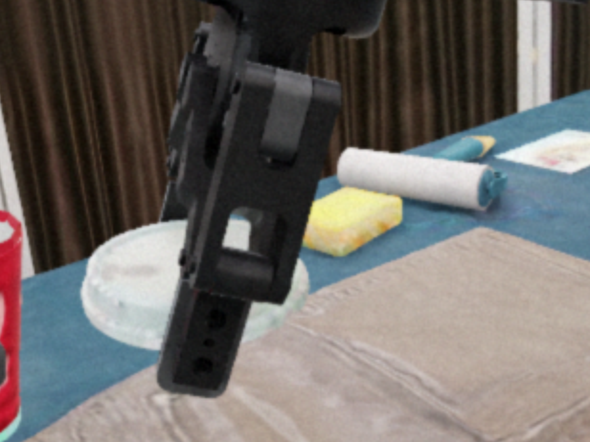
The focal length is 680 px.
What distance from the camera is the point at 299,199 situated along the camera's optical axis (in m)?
0.170

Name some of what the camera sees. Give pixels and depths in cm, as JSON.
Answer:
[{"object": "lint roller", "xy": [426, 180], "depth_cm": 72.9}, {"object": "white printed card", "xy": [575, 146], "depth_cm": 88.7}, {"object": "yellow sponge", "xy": [334, 228], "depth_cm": 63.4}]

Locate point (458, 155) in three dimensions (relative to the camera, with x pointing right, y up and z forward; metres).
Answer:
(0.184, 0.077, 0.822)

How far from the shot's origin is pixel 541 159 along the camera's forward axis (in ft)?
2.787

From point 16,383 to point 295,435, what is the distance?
0.170m

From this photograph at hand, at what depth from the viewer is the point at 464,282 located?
580 millimetres

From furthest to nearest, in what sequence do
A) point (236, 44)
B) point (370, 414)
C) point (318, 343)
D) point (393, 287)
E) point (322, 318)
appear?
1. point (393, 287)
2. point (322, 318)
3. point (318, 343)
4. point (370, 414)
5. point (236, 44)

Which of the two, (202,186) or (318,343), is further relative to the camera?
(318,343)

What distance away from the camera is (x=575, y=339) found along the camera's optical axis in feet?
1.657

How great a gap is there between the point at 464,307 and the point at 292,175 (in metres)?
0.405

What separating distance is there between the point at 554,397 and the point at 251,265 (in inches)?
12.63

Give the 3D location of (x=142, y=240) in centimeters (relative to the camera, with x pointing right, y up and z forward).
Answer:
(-6.1, -0.8, 26.5)

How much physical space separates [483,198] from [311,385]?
33.2 cm

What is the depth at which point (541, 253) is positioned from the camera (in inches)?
24.51

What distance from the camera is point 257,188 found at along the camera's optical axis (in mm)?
166

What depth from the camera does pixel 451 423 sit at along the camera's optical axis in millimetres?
410

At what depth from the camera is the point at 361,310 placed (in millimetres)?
540

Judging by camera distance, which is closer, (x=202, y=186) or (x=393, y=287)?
(x=202, y=186)
